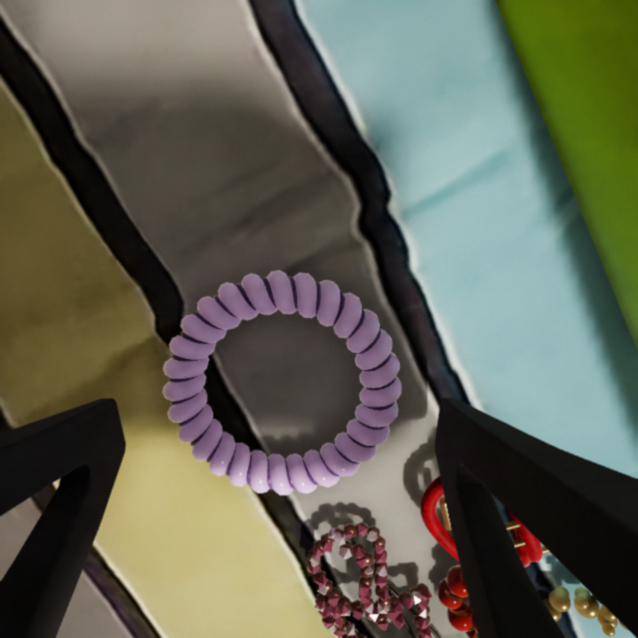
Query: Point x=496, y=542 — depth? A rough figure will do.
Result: 8 centimetres
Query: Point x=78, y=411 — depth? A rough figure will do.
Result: 8 centimetres
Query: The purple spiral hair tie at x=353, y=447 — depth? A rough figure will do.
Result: 10 centimetres
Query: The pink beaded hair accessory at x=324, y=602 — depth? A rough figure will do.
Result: 11 centimetres
